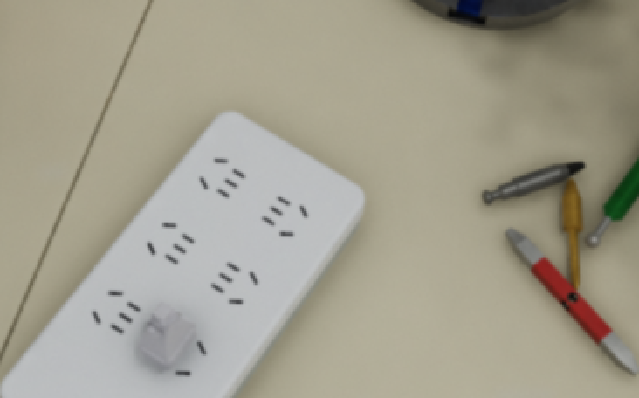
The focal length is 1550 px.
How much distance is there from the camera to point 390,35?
82.7cm

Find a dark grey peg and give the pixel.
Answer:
[554, 173]

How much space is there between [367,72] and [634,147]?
0.146 metres

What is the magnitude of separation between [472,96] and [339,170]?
0.083 meters

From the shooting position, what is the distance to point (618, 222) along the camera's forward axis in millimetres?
784

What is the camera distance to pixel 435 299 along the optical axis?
2.497 feet

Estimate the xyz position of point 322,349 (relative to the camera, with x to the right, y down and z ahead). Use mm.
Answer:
(1, 72, 747)

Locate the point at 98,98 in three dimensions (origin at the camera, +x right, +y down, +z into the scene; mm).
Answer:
(-113, -52, 802)

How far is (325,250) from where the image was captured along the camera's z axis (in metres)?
0.737

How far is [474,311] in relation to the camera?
759 mm

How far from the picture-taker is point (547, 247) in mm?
776

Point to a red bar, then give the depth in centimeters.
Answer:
(603, 337), 74.7 centimeters

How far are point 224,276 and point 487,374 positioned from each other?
13.5 cm

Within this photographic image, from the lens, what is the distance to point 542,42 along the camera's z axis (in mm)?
829

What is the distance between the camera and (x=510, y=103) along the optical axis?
2.662 ft

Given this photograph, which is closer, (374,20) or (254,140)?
(254,140)

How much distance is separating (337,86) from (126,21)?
11.7 centimetres

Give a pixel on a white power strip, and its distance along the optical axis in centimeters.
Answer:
[238,222], 74.1 centimeters

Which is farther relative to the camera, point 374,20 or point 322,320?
point 374,20
